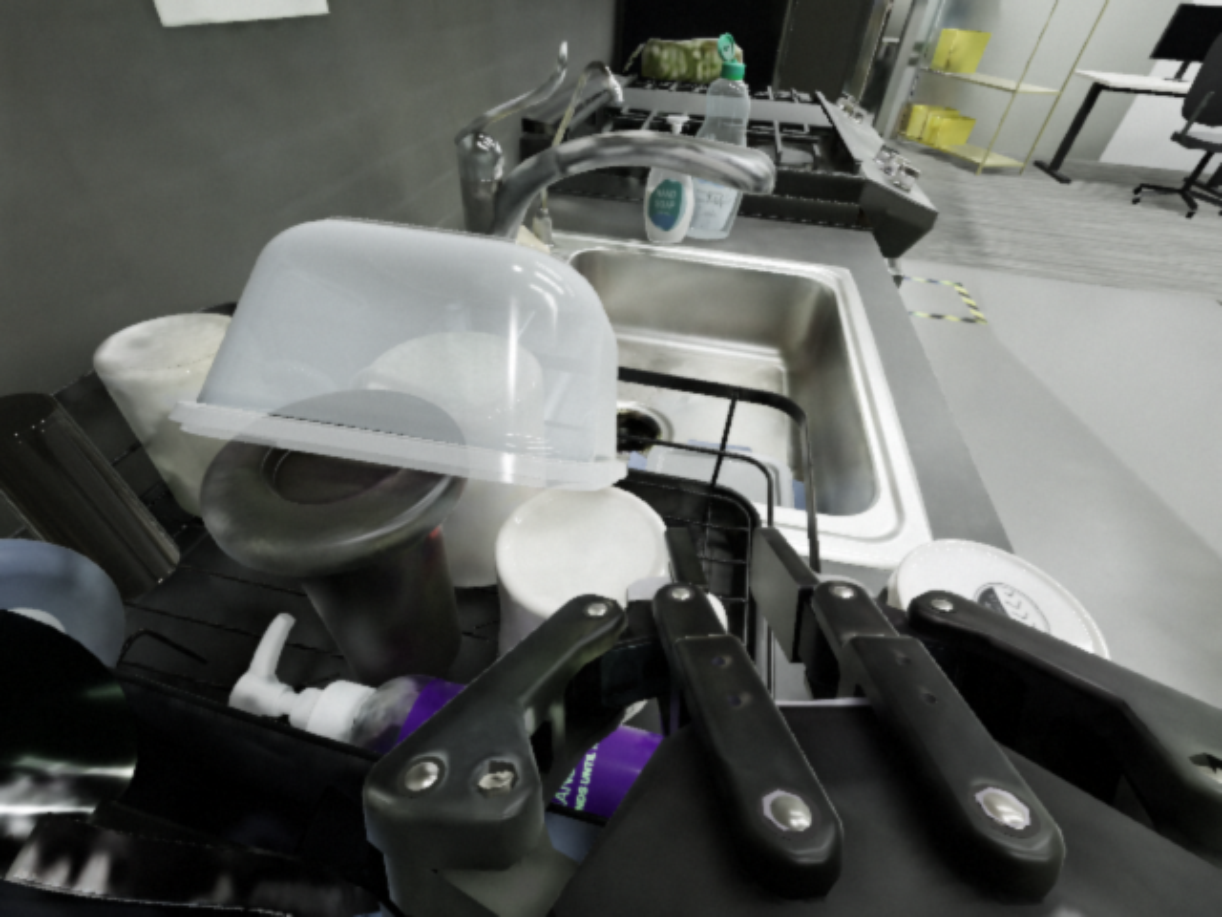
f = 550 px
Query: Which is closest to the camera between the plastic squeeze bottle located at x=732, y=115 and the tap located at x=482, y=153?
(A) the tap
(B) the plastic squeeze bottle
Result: (A)
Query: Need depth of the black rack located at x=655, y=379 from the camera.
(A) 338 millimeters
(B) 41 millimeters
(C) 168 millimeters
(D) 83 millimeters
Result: (A)
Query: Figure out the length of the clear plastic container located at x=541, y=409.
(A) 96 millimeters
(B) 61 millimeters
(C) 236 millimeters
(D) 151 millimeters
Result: (D)
